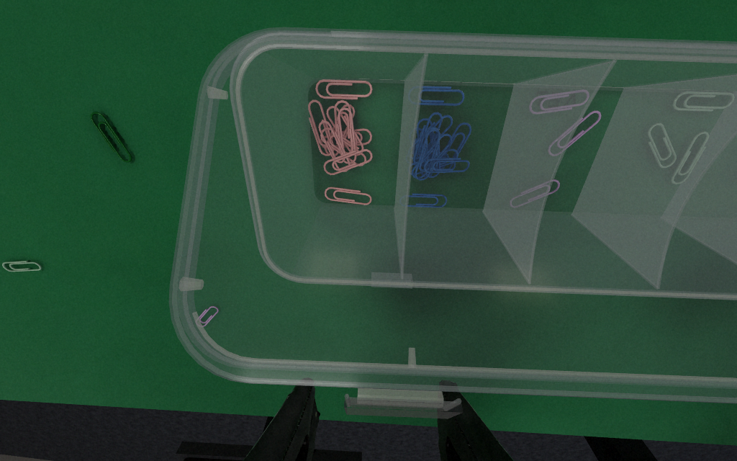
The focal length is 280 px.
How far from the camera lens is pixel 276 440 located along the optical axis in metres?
0.06

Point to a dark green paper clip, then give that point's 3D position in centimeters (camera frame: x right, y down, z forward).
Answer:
(106, 137), at (-14.6, -5.1, 15.4)

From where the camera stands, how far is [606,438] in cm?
37.5

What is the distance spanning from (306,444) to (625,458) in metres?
0.49

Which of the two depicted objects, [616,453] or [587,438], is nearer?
[616,453]

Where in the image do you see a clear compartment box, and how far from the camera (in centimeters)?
(520,193), 6.3 centimeters

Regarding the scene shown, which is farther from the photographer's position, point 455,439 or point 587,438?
point 587,438

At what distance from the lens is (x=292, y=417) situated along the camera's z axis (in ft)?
0.23

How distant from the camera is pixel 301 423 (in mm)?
72

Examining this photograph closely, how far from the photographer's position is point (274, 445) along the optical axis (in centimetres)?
6.2

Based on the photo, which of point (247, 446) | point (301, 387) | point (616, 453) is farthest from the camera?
point (616, 453)

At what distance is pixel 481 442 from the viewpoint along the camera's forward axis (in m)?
0.06

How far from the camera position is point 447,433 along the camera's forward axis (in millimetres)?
78

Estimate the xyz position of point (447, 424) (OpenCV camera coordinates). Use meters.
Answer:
(0.022, 0.055, 0.078)

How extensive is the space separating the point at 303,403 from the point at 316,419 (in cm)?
1.7

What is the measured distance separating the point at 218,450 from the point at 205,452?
0.045 ft

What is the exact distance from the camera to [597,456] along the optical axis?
1.271 ft

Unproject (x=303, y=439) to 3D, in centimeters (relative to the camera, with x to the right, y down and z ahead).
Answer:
(-1.7, 5.6, 7.4)
